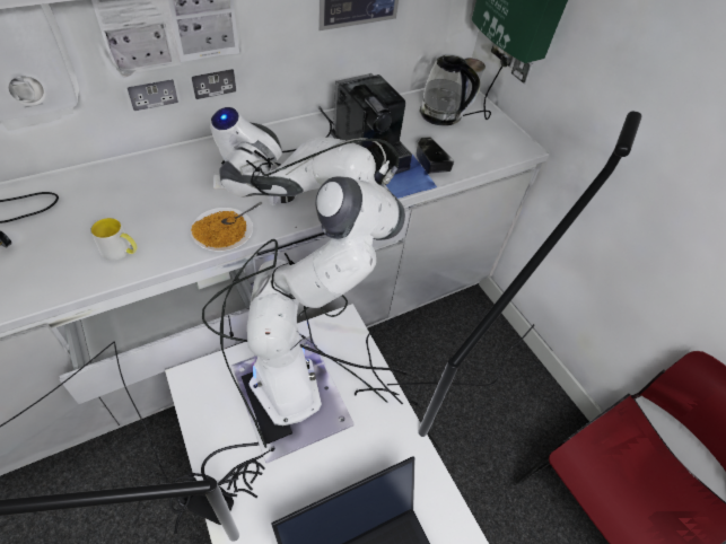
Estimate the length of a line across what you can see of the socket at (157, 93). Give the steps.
True span ≈ 14.4 cm
Edges: (131, 99), (175, 90)
Span in pixels = √((175 - 131)² + (99 - 90)²) = 45 px
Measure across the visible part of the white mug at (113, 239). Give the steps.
True span ≈ 12.2 cm
Edges: (103, 219), (123, 257)
Span in pixels = √((123 - 103)² + (257 - 219)²) = 43 px
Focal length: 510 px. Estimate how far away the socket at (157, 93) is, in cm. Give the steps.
Distance = focal length × true span / span in pixels = 510 × 14.4 / 45 = 163.2 cm
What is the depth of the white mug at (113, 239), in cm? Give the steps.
Distance = focal length × true span / span in pixels = 510 × 12.2 / 43 = 144.7 cm
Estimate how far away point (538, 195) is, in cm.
215.1
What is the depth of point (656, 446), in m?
1.747
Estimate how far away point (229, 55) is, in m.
1.712
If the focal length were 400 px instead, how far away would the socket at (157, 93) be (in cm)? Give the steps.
Distance = focal length × true span / span in pixels = 400 × 14.4 / 45 = 128.0 cm
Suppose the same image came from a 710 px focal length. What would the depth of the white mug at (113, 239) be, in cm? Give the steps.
Distance = focal length × true span / span in pixels = 710 × 12.2 / 43 = 201.4 cm
